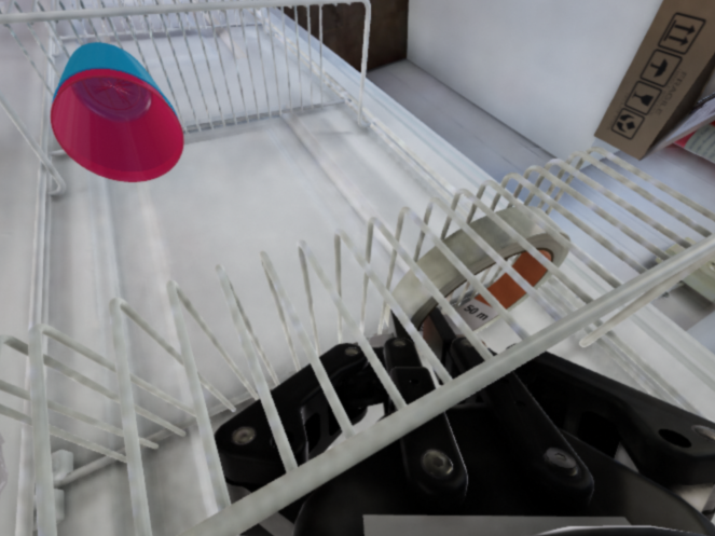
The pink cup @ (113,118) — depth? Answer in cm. 29.6
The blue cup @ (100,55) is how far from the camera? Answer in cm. 23.9
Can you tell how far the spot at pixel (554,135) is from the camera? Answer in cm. 84.9
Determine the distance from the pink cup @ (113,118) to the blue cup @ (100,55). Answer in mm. 68
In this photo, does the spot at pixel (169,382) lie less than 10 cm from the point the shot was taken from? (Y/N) N
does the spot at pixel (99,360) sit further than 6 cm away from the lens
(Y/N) Y
